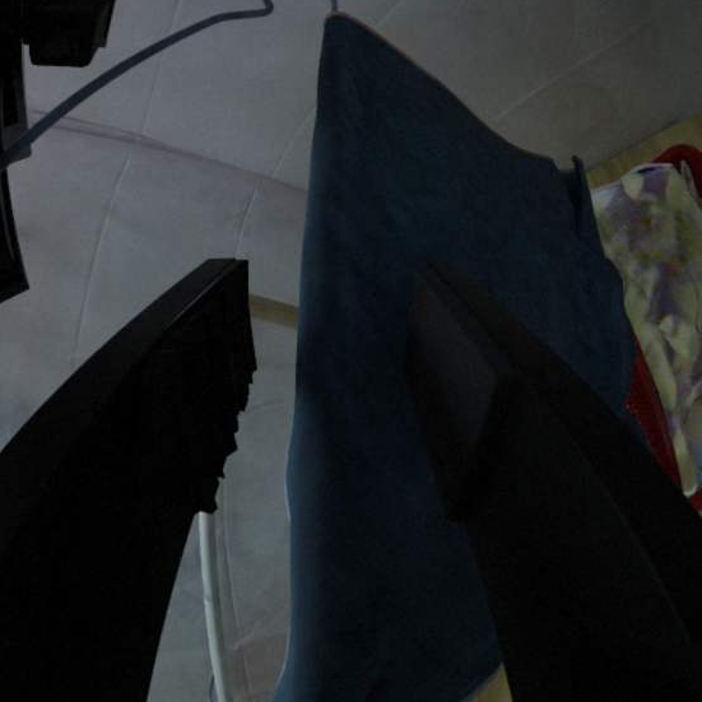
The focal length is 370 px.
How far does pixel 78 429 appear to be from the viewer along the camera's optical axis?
2.5 centimetres

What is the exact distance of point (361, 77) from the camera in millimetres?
122

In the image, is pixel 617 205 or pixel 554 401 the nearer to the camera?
pixel 554 401

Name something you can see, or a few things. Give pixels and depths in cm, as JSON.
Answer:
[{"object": "wooden drying rack", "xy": [213, 612], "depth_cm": 22.0}, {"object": "wire hanger", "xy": [73, 101], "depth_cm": 6.3}]

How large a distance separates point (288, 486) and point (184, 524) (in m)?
0.040

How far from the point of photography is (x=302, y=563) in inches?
2.99

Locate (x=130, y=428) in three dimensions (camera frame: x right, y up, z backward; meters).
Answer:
(-0.023, -0.008, -0.033)

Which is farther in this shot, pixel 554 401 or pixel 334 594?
pixel 334 594

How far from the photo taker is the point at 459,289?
6.2 cm

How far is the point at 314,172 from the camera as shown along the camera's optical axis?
4.02 inches

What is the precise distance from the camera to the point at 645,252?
291 mm

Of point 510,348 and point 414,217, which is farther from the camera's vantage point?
point 414,217

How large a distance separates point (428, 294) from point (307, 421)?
4.0cm

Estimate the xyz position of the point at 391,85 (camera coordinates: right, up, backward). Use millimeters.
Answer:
(19, 119, -135)

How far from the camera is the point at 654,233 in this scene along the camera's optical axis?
0.279m

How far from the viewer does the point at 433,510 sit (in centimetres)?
9.7

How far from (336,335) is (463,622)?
0.359ft

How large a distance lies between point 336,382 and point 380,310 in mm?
26
